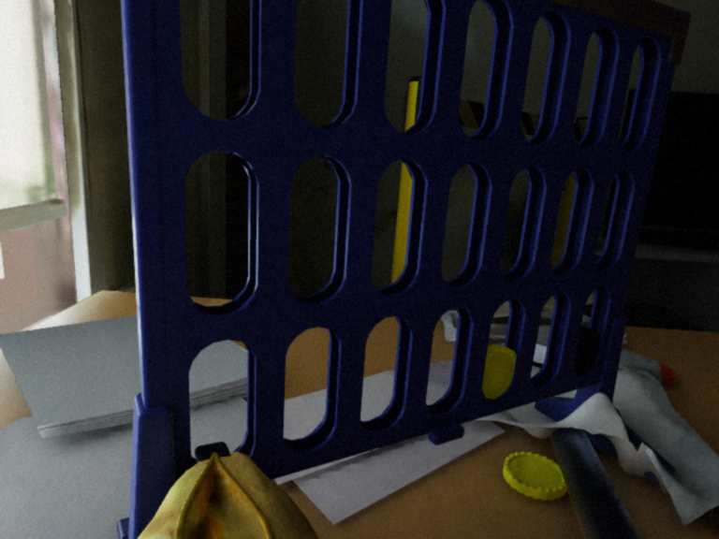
Depth of the yellow disc at <550, 481> from the viewer (centimeters)? A rough figure will do. Don't use digits.
Answer:
Twenty-six centimetres.
Is the surface at <162, 206> nearer the camera than the surface at <610, 113>, or is it the reverse?
Answer:
The surface at <162, 206>.
For this image, determine the depth of the surface at <356, 135>. Give it in centimeters. A rough figure will do. Don't use digits.
Answer:
Seventeen centimetres.
I'd like the distance from the camera to the surface at <481, 88>. Give it in centimeters. A rough figure will do. Don't use digits.
Answer:
One hundred ninety-four centimetres.
Guess how far the surface at <263, 482> is from the lens. Give it in centimeters. A rough figure will do. Don't use digits.
Answer:
Sixteen centimetres.
Estimate the distance from the camera to the surface at <284, 84>. Give it in centimeters. A rough figure will do. Don't use digits.
Answer:
Fifteen centimetres.
